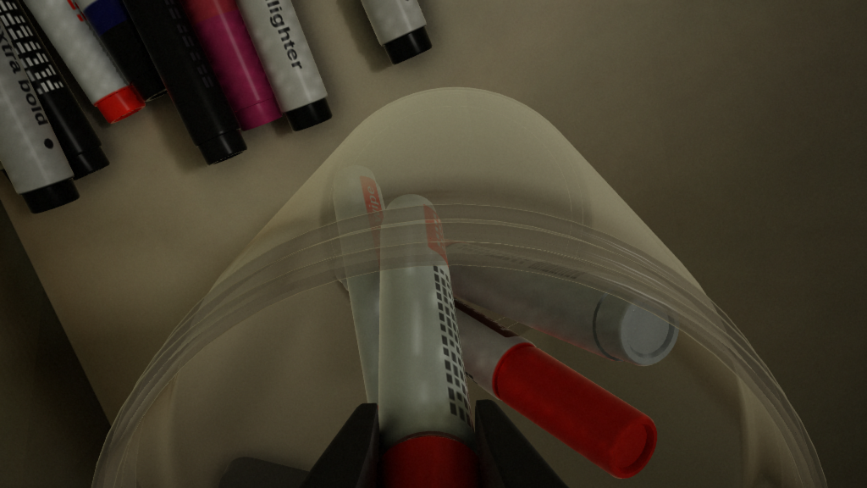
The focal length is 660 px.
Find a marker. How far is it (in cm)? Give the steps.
Position in the image: (273, 31)
Endpoints: (263, 67), (309, 48)
Size in the image = sqrt((309 - 263)^2 + (67 - 48)^2) = 50 px
Actual size: about 1.7 cm
Distance from the camera = focal length * actual size / size in the image = 660 * 1.7 / 50 = 22.4 cm
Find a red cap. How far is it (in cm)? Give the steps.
Position in the image: (542, 387)
Endpoints: (505, 362), (650, 459)
Size in the image = sqrt((650 - 505)^2 + (459 - 362)^2) = 174 px
Actual size: about 4.1 cm
Distance from the camera = focal length * actual size / size in the image = 660 * 4.1 / 174 = 15.6 cm
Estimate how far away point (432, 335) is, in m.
0.13
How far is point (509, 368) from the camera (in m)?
0.17
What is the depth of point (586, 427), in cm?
14.4
